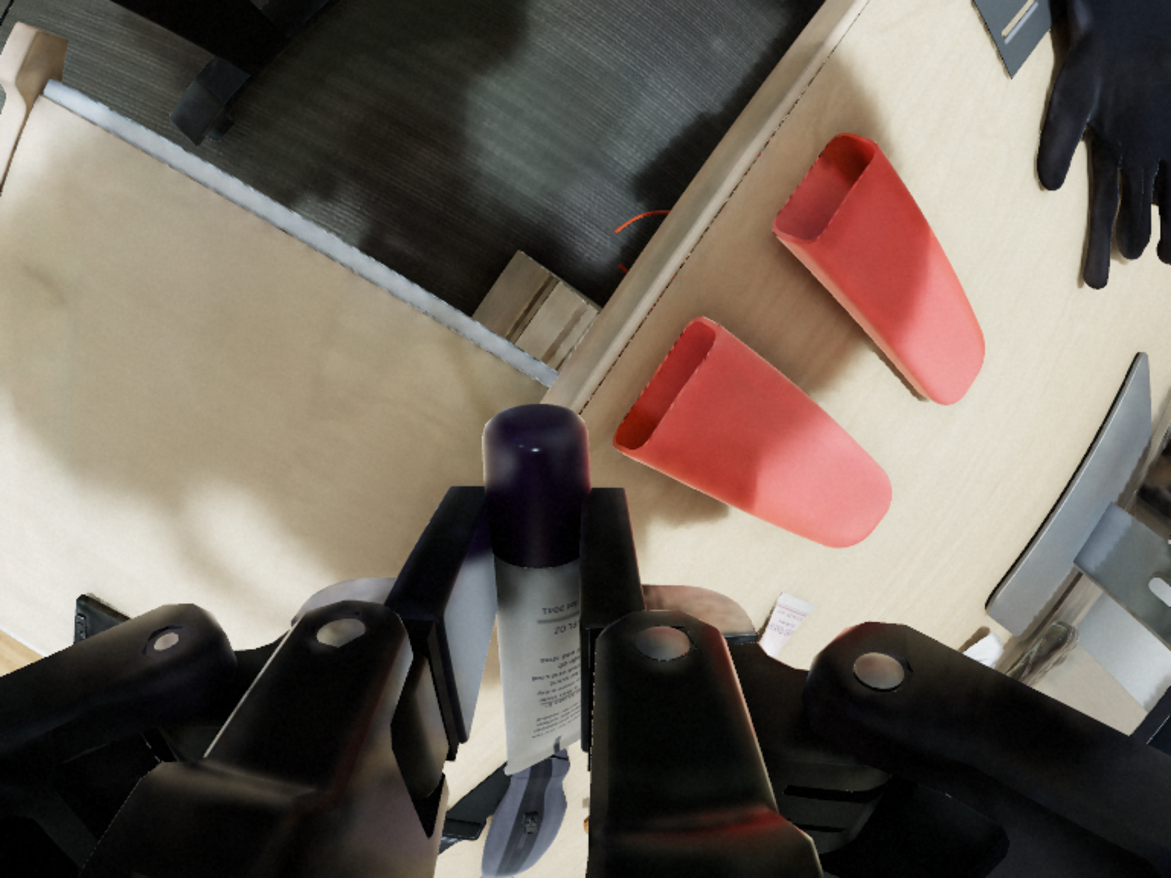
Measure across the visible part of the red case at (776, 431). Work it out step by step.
Actual size ~ 4.1 cm
Endpoints: (728, 505), (804, 391)
Size in pixels = sqrt((804 - 728)**2 + (505 - 391)**2) = 137 px
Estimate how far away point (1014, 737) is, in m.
0.026
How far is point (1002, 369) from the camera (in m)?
0.195
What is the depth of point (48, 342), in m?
0.143
